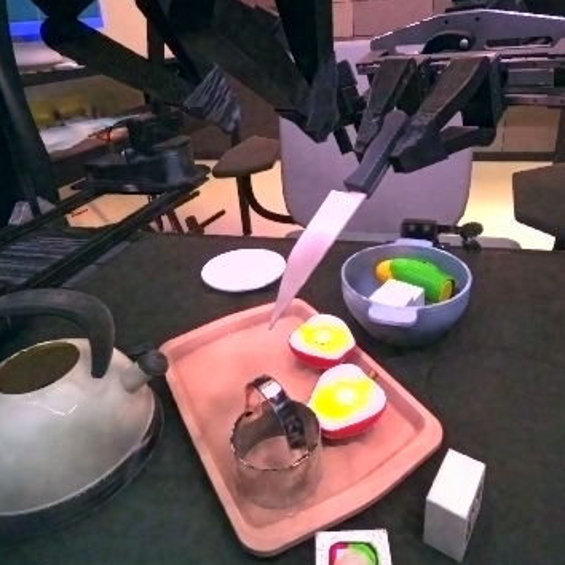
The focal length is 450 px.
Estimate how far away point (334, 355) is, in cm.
36.3
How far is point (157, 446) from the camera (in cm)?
32.0
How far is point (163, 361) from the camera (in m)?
0.31
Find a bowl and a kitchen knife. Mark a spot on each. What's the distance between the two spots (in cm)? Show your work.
Bowl: pixel (425, 321), depth ≈ 37.2 cm
Kitchen knife: pixel (335, 222), depth ≈ 23.6 cm
Offset in the image plane ≈ 11.3 cm
Depth offset = 37.2 - 23.6 = 13.6 cm
Total distance = sqrt(offset in the image plane^2 + depth offset^2) = sqrt(11.3^2 + 13.6^2) = 17.7 cm
